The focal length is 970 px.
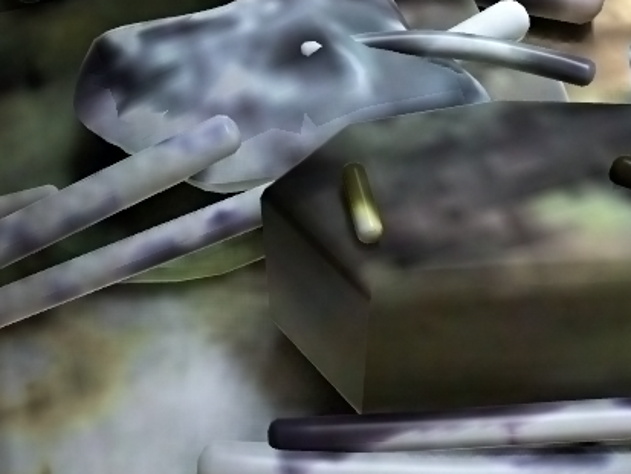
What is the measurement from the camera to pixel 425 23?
13.6 cm

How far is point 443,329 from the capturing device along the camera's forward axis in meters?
0.091

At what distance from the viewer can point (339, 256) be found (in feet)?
0.290

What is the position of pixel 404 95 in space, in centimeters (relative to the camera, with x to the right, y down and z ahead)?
(0.9, -1.5, 10.6)

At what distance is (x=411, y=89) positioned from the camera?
107mm

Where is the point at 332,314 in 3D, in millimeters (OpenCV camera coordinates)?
(1, 8, 96)

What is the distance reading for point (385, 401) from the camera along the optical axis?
4.04 inches

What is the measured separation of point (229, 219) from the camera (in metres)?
0.099

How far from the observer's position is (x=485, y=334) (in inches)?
3.63

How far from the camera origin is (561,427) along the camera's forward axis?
0.318ft

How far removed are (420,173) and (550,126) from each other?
0.013m

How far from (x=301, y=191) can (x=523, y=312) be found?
0.022m

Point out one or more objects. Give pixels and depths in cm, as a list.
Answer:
- mottled pen (393,453): 9.7 cm
